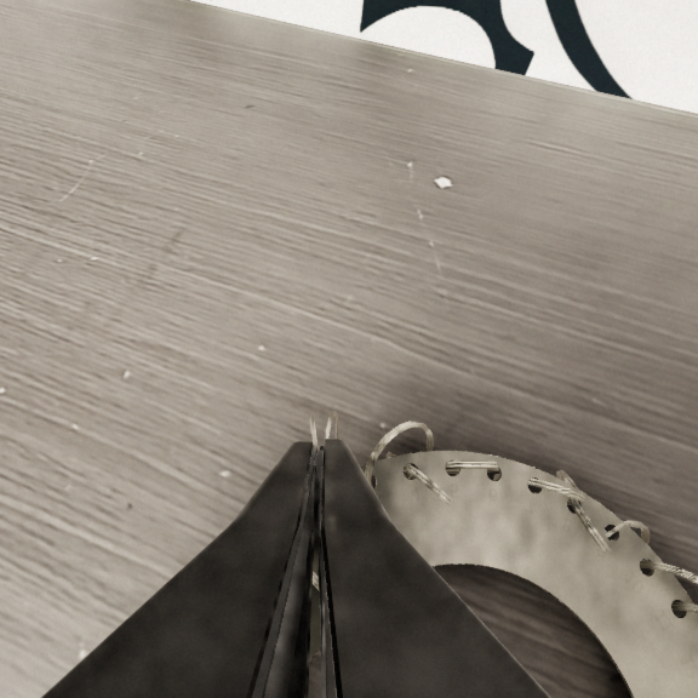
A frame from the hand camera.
* **jaw tip to the keyring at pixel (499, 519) distance (centimeters):** 5.2
* **forward gap from the gripper tips along the approach axis to the spot at pixel (7, 282) (centimeters):** 9.1
* **the spot at pixel (372, 299) range from camera (centimeters):** 15.2
* **the spot at pixel (372, 299) side-to-side offset from the gripper axis (centimeters; count right as positive):** +2.0
* **the spot at pixel (7, 282) side relative to gripper (left/right):** left
